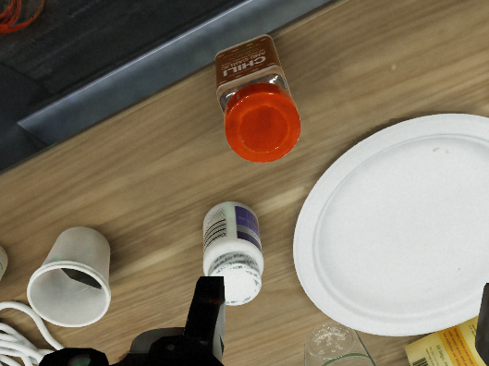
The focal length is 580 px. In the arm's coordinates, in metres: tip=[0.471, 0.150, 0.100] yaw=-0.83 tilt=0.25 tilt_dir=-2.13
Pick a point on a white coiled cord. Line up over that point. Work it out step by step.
White coiled cord: pixel (18, 347)
Spot straight below the gripper: (276, 76)
Gap right in the image ~ -0.216 m
Gap up in the image ~ -0.264 m
Image right, in the arm's axes = (cos(yaw), sin(yaw)) = (cos(-0.83), sin(-0.83)) = (0.675, -0.738)
Image up, in the arm's axes = (-sin(yaw), cos(yaw)) = (0.738, 0.675)
Move = gap right * image right + gap up * image up = -0.216 * (0.675, -0.738) + (-0.264) * (0.738, 0.675) = (-0.341, -0.019) m
New position = tip + move = (0.471, 0.150) + (-0.341, -0.019) = (0.130, 0.131) m
Distance to move = sqrt((-0.341)**2 + (-0.019)**2) = 0.342 m
Lined up to begin with (within 0.02 m)? 0.342 >= 0.02, so no
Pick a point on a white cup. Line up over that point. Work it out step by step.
White cup: pixel (58, 301)
Spot straight below the gripper: (276, 76)
Gap right in the image ~ -0.165 m
Gap up in the image ~ -0.197 m
Image right, in the arm's axes = (cos(yaw), sin(yaw)) = (cos(-0.83), sin(-0.83)) = (0.675, -0.738)
Image up, in the arm's axes = (-sin(yaw), cos(yaw)) = (0.738, 0.675)
Move = gap right * image right + gap up * image up = -0.165 * (0.675, -0.738) + (-0.197) * (0.738, 0.675) = (-0.257, -0.011) m
New position = tip + move = (0.471, 0.150) + (-0.257, -0.011) = (0.214, 0.139) m
Distance to move = sqrt((-0.257)**2 + (-0.011)**2) = 0.257 m
Lined up to begin with (within 0.02 m)? 0.257 >= 0.02, so no
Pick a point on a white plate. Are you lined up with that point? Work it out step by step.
White plate: pixel (381, 259)
Spot straight below the gripper: (276, 76)
Gap right in the image ~ 0.111 m
Gap up in the image ~ -0.193 m
Image right, in the arm's axes = (cos(yaw), sin(yaw)) = (cos(-0.83), sin(-0.83)) = (0.675, -0.738)
Image up, in the arm's axes = (-sin(yaw), cos(yaw)) = (0.738, 0.675)
Move = gap right * image right + gap up * image up = 0.111 * (0.675, -0.738) + (-0.193) * (0.738, 0.675) = (-0.068, -0.212) m
New position = tip + move = (0.471, 0.150) + (-0.068, -0.212) = (0.403, -0.062) m
Distance to move = sqrt((-0.068)**2 + (-0.212)**2) = 0.223 m
Lined up (within 0.02 m)? 0.223 >= 0.02, so no
